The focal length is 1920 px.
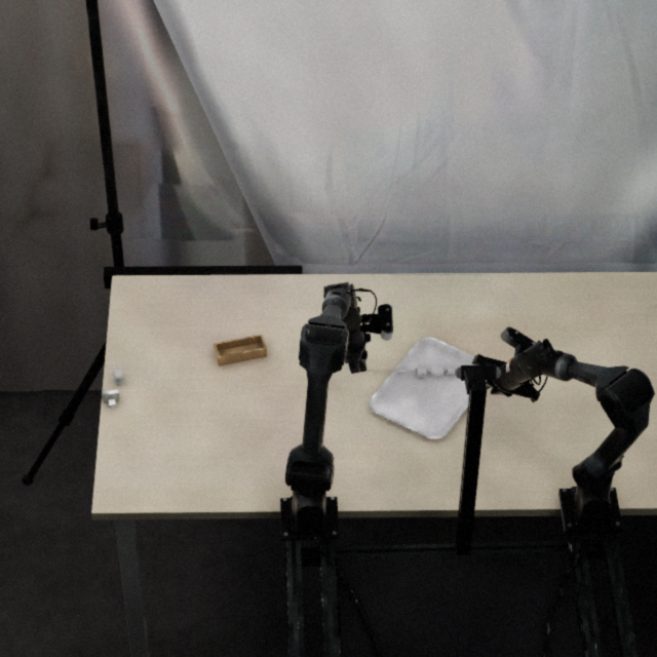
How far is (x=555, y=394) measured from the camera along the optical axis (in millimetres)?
4422

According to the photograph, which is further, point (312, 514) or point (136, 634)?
point (136, 634)

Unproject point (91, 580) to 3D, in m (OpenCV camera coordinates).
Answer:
(-0.611, 0.651, 4.959)

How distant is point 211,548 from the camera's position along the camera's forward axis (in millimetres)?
5031

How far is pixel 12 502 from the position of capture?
16.837 ft

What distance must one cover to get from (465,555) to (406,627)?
228 mm

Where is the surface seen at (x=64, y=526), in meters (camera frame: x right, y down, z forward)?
(-0.699, 0.523, 5.079)

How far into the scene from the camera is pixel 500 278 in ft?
15.348

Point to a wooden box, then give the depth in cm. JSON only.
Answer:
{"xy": [223, 349], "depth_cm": 450.1}

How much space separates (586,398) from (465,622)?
2.246 ft

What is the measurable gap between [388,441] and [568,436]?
40.6 cm

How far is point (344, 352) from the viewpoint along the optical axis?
13.058ft

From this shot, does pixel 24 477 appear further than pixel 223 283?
Yes

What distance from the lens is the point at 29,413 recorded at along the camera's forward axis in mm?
5347

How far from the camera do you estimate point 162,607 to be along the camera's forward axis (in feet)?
16.089

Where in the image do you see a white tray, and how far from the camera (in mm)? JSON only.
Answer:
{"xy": [437, 406], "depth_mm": 4391}

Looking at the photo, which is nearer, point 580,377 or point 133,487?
point 580,377

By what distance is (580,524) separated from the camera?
412.5 cm

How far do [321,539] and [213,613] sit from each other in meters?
0.872
